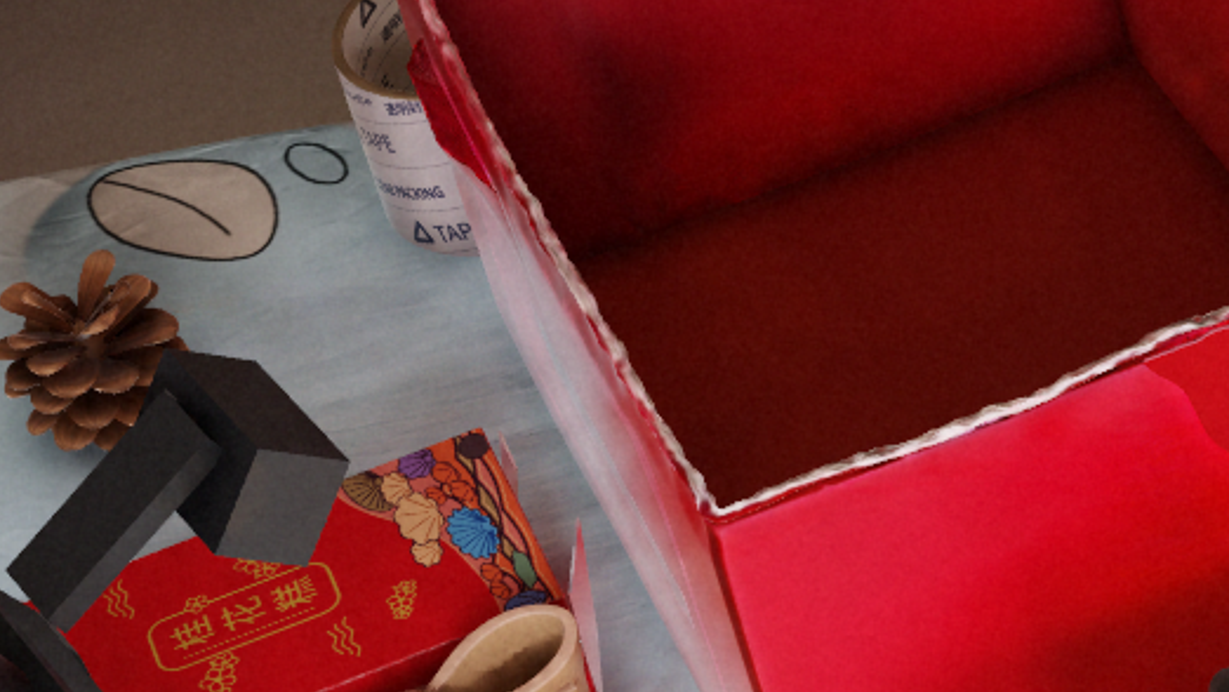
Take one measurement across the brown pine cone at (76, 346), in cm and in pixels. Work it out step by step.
Real size: about 4.4 cm
Edge pixels: (33, 404), (132, 273)
Size in the image = sqrt((132 - 33)^2 + (404 - 273)^2) = 164 px
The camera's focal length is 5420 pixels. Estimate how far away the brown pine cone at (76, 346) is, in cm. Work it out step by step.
Distance from the camera = focal length * real size / size in the image = 5420 * 4.4 / 164 = 145.4 cm
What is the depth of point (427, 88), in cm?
128.5
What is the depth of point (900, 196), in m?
1.380
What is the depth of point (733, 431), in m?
1.321
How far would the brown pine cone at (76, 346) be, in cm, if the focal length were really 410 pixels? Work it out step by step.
Distance from the camera = focal length * real size / size in the image = 410 * 4.4 / 164 = 11.0 cm
